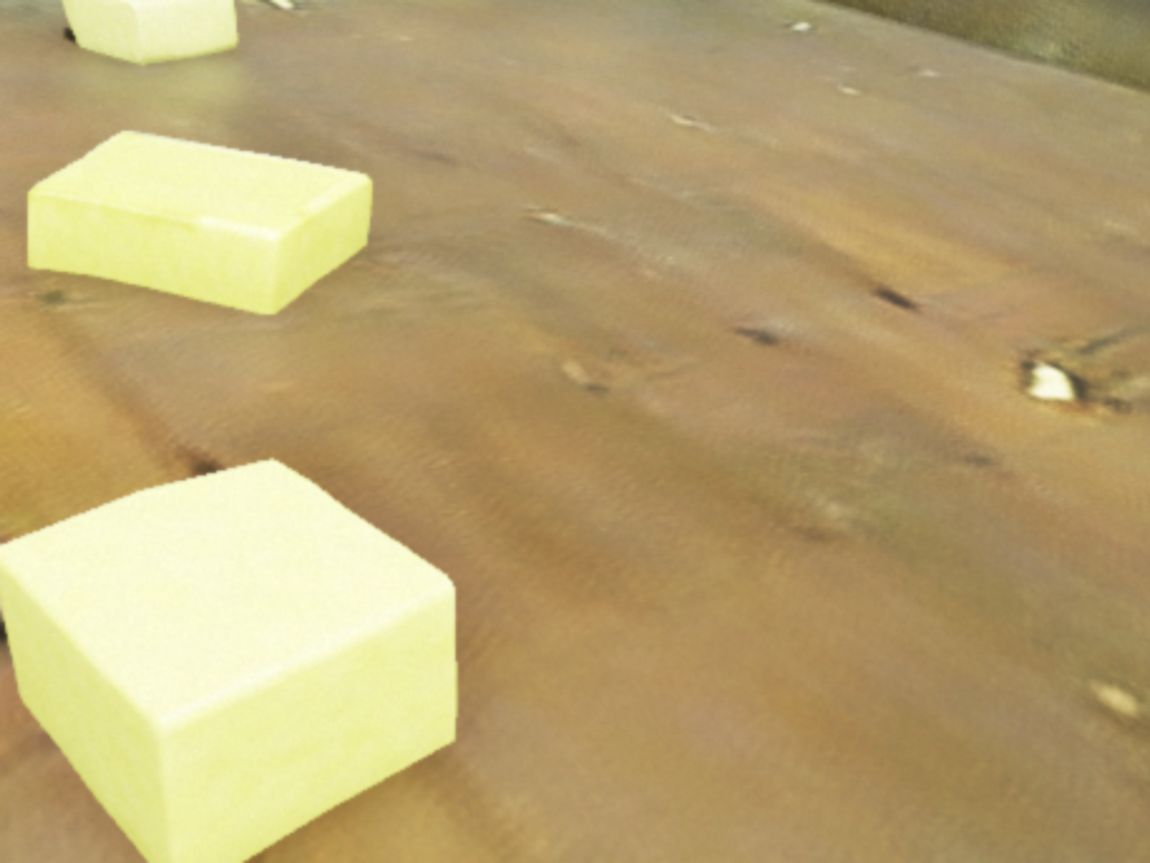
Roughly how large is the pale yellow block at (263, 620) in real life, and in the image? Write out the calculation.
True size: about 4.0 cm
Endpoints: (55, 743), (397, 543)
Size in pixels = sqrt((397 - 55)^2 + (743 - 543)^2) = 396 px
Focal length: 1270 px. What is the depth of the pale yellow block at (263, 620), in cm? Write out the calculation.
Distance = focal length * true size / size in pixels = 1270 * 4.0 / 396 = 12.8 cm
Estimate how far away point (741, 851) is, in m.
0.127
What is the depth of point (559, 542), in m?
0.171
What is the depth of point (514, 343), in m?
0.222
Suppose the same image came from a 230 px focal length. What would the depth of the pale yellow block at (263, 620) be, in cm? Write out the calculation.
Distance = focal length * true size / size in pixels = 230 * 4.0 / 396 = 2.3 cm
